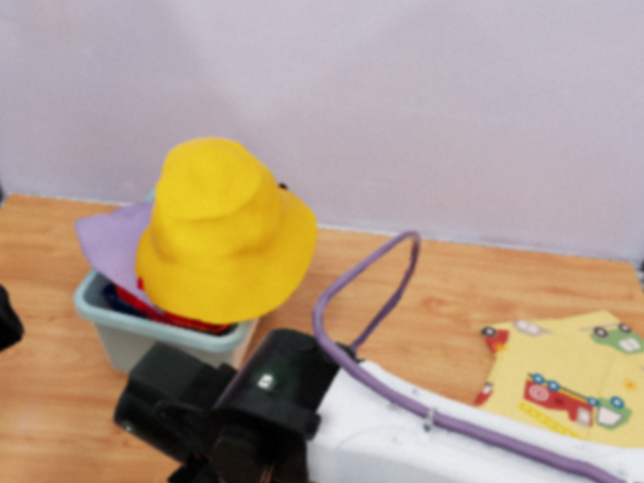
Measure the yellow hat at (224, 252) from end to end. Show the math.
Real size ≈ 20.7 cm
Opposite edges: (203, 322), (253, 156)
Size in the image = √((253 - 203)² + (322 - 156)²) = 173 px
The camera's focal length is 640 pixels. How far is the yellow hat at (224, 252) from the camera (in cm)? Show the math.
Distance = focal length · real size / size in the image = 640 · 20.7 / 173 = 76.6 cm
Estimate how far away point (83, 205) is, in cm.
110.6
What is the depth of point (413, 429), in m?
0.333
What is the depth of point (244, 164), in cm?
74.7
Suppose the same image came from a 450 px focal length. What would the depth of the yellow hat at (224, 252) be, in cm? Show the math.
Distance = focal length · real size / size in the image = 450 · 20.7 / 173 = 53.8 cm
